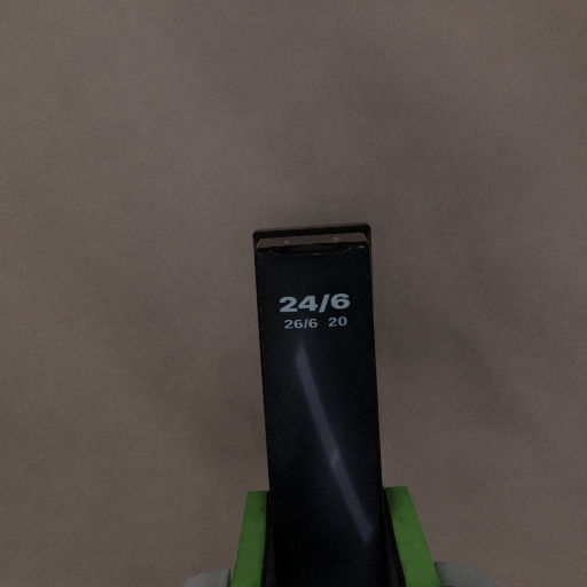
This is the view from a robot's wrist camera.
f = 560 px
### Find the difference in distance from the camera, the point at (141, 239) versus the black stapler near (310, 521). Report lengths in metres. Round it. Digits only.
0.08

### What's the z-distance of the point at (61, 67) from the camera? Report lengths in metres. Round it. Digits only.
0.20

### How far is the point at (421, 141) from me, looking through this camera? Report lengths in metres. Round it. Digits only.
0.21

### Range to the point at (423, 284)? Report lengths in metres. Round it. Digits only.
0.22

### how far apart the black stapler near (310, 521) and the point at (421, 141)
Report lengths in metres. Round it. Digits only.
0.14

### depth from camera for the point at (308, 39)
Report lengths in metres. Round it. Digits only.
0.20

